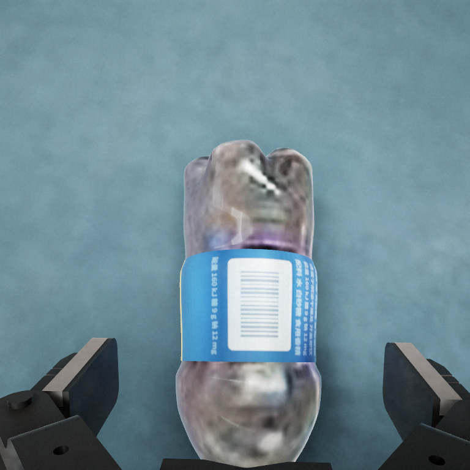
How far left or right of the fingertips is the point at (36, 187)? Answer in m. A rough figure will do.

Left: 0.12 meters.

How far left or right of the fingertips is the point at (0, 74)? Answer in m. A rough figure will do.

Left: 0.15 meters.

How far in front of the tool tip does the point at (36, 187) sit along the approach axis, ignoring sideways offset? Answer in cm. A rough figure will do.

Approximately 9 centimeters.

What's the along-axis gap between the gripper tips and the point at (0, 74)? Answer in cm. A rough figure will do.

Approximately 12 centimeters.

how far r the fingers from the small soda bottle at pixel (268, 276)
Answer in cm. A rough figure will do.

Approximately 3 centimeters.

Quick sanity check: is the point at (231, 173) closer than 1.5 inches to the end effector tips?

No.

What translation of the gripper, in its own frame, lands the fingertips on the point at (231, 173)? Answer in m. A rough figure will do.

Left: 0.01 meters, then up: 0.06 meters, then forward: 0.03 meters.

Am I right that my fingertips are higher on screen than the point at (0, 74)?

No.

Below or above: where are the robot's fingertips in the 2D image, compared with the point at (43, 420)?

Above.

